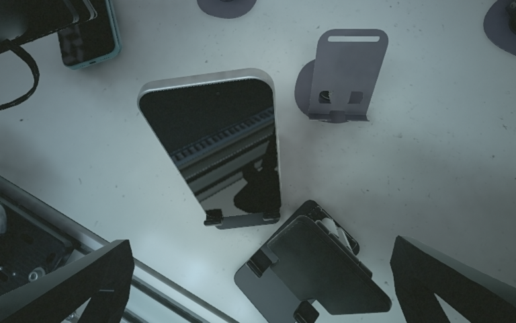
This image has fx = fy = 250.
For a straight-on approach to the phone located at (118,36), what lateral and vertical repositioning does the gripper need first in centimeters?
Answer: 18.3 cm to the left and 8.3 cm up
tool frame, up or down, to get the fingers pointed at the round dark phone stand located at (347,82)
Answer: Up
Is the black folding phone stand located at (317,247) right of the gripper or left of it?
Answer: Right
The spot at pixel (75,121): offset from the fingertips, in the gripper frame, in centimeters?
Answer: 22.7 cm to the left, 1.3 cm down and 23.5 cm forward
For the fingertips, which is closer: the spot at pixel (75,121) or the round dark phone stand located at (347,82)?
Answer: The round dark phone stand located at (347,82)
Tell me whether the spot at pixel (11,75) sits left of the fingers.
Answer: Yep
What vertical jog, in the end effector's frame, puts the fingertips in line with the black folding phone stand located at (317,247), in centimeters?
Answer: 3.7 cm down
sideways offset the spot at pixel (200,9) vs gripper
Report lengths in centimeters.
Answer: 7.8 cm to the left
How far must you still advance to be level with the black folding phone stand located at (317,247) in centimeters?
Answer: 4.4 cm
